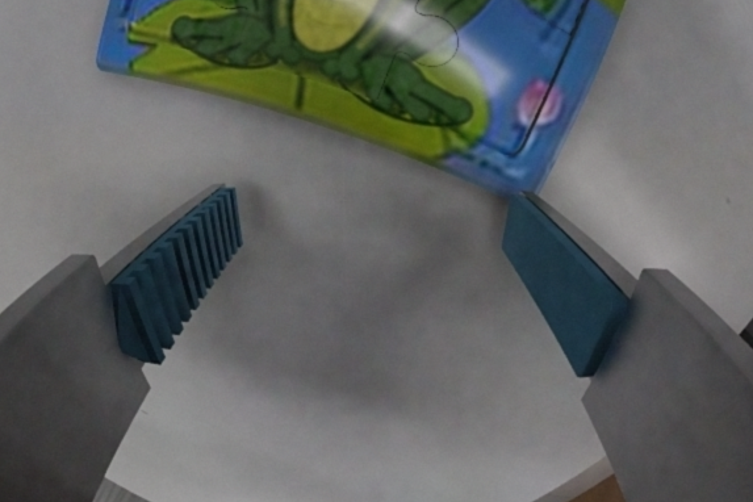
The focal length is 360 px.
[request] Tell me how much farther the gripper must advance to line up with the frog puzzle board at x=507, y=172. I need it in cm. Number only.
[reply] 1.4
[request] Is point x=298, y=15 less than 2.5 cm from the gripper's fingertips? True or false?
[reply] False.
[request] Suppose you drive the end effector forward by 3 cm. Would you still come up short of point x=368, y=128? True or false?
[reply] False.
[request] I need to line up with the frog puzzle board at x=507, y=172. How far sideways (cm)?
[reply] 3.9 to the right
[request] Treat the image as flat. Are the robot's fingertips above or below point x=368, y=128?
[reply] Below.
